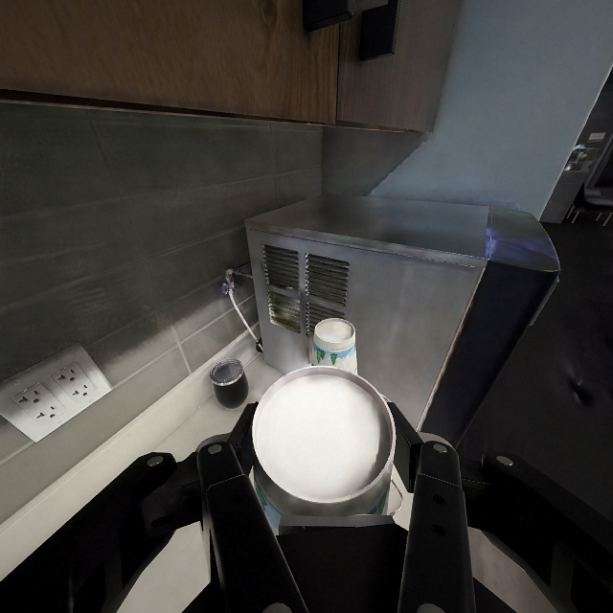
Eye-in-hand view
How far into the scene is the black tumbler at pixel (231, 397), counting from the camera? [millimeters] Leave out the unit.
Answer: 611
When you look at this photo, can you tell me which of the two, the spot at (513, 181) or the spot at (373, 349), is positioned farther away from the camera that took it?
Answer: spot at (513, 181)
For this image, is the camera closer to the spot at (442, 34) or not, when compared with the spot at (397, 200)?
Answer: Yes.
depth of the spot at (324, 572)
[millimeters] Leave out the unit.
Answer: 52
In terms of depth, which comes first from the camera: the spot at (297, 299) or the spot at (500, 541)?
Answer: spot at (500, 541)
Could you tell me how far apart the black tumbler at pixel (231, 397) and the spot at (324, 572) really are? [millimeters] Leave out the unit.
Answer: 613
